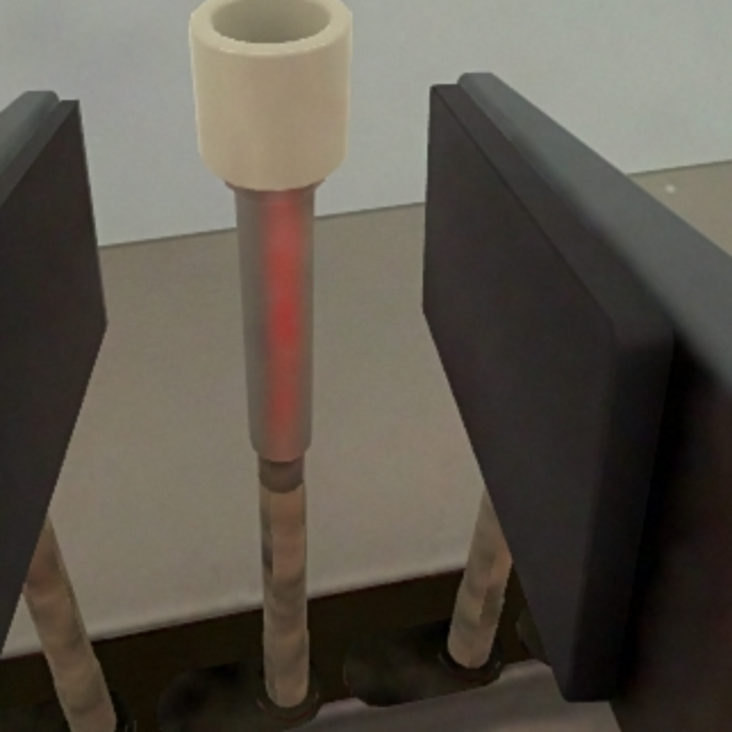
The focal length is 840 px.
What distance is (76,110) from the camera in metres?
0.082

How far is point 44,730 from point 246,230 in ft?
0.563

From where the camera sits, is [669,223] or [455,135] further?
[455,135]

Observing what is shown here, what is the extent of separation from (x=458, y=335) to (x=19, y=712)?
20.5 centimetres

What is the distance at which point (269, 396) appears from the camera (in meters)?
0.148

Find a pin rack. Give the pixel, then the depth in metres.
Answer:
(183,708), 0.240 metres

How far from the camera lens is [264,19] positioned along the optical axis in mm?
109

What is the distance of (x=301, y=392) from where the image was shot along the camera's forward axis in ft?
0.491

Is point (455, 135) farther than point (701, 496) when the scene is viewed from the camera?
Yes

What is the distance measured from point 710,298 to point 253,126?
69 mm

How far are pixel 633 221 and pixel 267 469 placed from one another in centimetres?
12.1

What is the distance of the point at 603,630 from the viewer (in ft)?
0.189

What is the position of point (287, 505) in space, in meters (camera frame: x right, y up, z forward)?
(-0.017, -0.026, 0.175)

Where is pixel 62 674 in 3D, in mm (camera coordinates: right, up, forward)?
(-70, -67, 199)

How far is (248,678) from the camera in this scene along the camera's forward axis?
246mm

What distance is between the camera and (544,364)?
0.191 ft

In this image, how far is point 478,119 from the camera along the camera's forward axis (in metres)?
0.076
